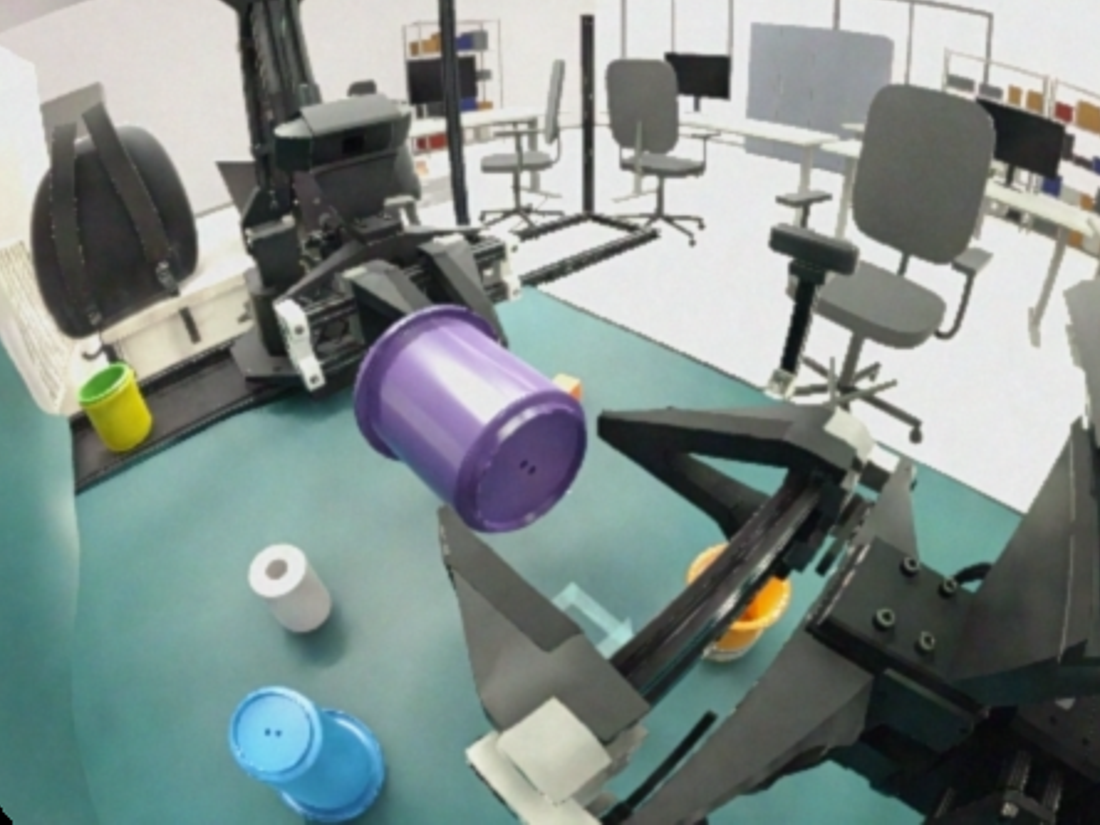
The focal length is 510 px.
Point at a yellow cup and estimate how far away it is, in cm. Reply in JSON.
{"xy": [87, 395], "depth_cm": 39.6}
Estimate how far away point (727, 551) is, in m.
0.12
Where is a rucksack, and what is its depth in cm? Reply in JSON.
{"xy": [110, 229], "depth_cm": 70.4}
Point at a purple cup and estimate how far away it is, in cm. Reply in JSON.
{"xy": [471, 390], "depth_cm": 16.4}
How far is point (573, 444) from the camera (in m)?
0.19
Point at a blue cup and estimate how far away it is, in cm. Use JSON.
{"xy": [268, 744], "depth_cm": 15.8}
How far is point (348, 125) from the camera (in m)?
0.25
